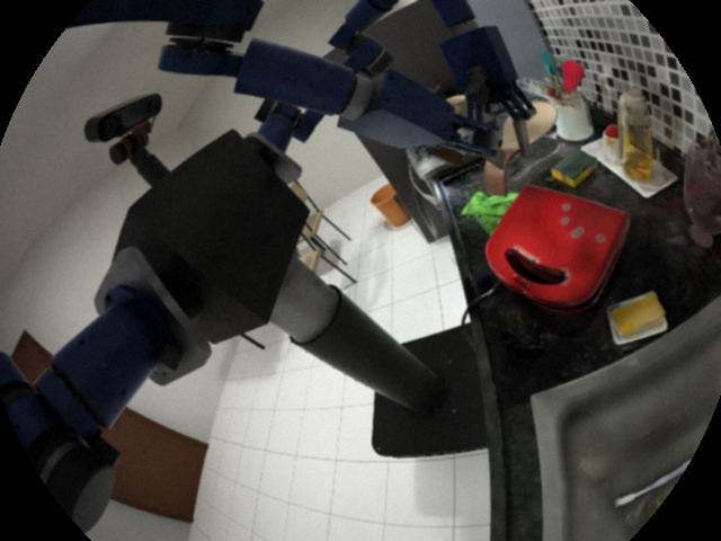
Prompt: I'm wondering how far the white rectangular tray at x=596, y=151 is from the red spatula at x=573, y=73. Answer in meters. Roughly is fine.
Response: 0.20

Prompt: Is it the case that pixel x=212, y=256 lies farther from the camera than the white utensil crock at x=575, y=120? (Y/N)
Response: N.

Prompt: From the camera's point of view, which is nearer: the red spatula at x=573, y=73 or the yellow sponge at x=624, y=322?
Response: yellow sponge

